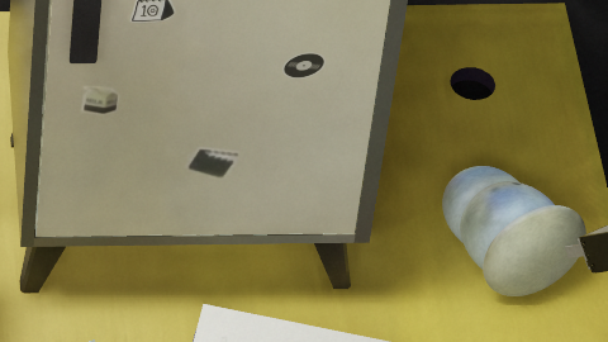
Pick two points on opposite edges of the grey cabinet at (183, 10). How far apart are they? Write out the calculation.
True size: about 46.4 cm
Edges: (10, 1), (404, 22)
Size in pixels = sqrt((404 - 10)^2 + (22 - 1)^2) = 395 px
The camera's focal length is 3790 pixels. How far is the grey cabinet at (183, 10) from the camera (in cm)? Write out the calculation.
Distance = focal length * true size / size in pixels = 3790 * 46.4 / 395 = 445.2 cm
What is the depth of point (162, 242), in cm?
438.8
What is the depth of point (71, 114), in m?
4.223
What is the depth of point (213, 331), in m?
4.369
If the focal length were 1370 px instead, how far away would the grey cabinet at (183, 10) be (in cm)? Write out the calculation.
Distance = focal length * true size / size in pixels = 1370 * 46.4 / 395 = 160.9 cm
